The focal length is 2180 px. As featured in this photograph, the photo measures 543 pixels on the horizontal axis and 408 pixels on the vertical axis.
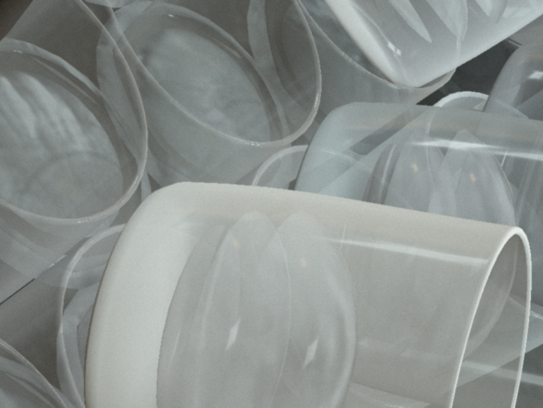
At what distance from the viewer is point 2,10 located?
0.552ft

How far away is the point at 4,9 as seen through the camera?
0.169 meters

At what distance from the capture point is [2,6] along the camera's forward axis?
16.6cm

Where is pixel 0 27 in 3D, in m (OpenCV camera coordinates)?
(-0.022, -0.014, 0.178)

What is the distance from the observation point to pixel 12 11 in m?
0.176

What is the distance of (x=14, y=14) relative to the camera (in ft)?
0.589

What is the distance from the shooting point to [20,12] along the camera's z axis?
182mm

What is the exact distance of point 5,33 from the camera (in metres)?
0.186

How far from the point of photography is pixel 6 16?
174mm

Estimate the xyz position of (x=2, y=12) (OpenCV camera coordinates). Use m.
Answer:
(-0.021, -0.015, 0.169)

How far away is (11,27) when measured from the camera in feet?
0.610

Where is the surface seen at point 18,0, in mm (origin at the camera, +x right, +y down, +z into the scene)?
(-20, -16, 173)
